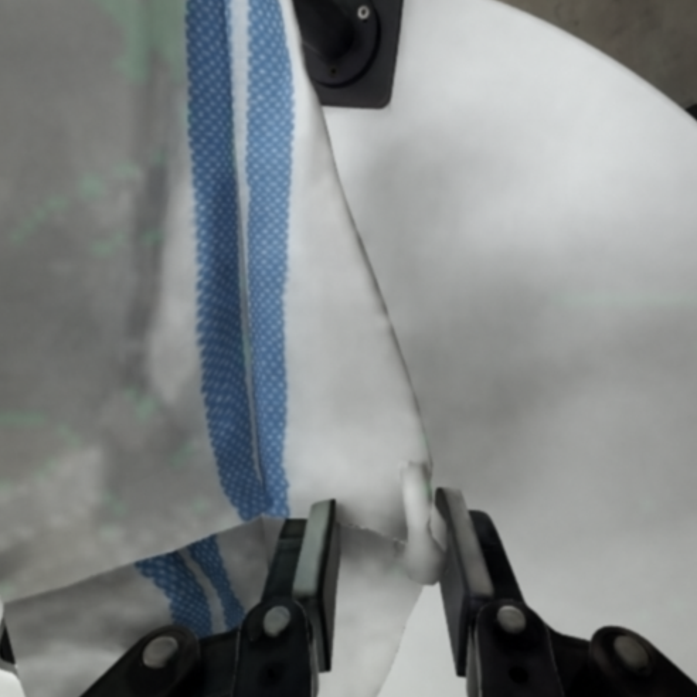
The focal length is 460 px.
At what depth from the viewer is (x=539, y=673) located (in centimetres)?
7.5

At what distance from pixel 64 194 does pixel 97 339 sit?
0.026 metres

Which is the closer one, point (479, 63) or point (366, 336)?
point (366, 336)

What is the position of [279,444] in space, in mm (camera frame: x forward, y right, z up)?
(117, -17, -23)

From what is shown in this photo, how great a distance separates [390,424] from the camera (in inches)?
4.58

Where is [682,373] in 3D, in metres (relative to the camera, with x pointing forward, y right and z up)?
(0.263, 0.197, -0.014)

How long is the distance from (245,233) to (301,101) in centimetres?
3.1

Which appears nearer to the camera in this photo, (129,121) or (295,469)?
(129,121)

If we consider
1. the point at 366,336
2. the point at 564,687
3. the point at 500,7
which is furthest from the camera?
the point at 500,7

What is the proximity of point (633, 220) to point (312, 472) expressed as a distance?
0.238m

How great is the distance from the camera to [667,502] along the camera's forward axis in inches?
11.34

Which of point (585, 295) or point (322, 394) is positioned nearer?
point (322, 394)

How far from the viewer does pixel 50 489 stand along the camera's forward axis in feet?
0.279

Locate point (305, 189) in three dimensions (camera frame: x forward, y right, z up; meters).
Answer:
(0.103, -0.010, 0.036)

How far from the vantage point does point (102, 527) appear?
9.1cm

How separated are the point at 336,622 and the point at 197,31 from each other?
6.24 inches

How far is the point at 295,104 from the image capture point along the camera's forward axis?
9.9cm

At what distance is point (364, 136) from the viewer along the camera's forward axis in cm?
29.1

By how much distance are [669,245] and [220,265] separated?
0.840 feet

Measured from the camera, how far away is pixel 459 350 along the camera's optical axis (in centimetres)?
31.0

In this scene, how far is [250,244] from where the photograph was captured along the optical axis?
0.350ft

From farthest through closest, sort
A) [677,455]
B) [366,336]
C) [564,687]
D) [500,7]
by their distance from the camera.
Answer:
[677,455] > [500,7] > [366,336] > [564,687]

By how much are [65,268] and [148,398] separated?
29 mm
